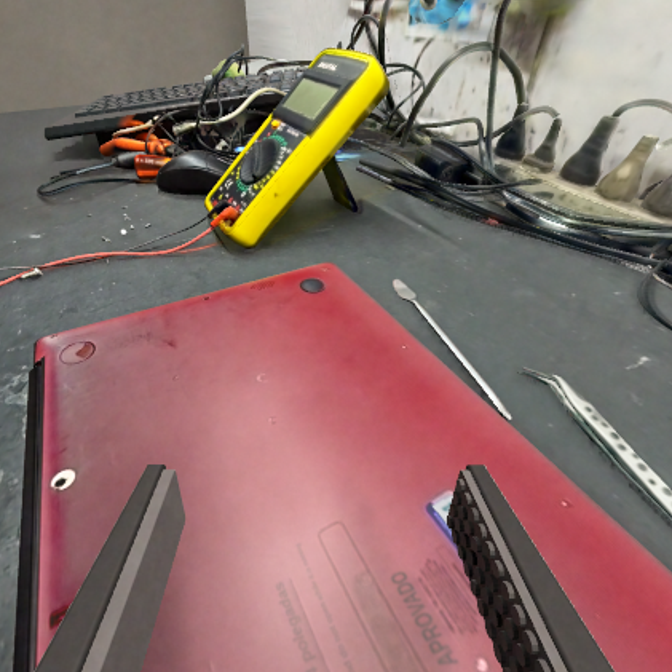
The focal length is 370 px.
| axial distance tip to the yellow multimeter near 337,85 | 29.7 cm |
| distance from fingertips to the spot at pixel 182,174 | 41.6 cm |
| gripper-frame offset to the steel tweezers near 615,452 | Right: 15.5 cm, down: 5.8 cm and forward: 5.8 cm |
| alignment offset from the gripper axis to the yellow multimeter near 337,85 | Right: 2.7 cm and up: 12.1 cm |
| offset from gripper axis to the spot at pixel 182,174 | Left: 14.3 cm and up: 3.9 cm |
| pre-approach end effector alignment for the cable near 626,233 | Right: 27.7 cm and up: 0.6 cm |
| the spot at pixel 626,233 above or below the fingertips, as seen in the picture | Above |
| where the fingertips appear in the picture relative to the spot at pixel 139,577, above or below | Above |
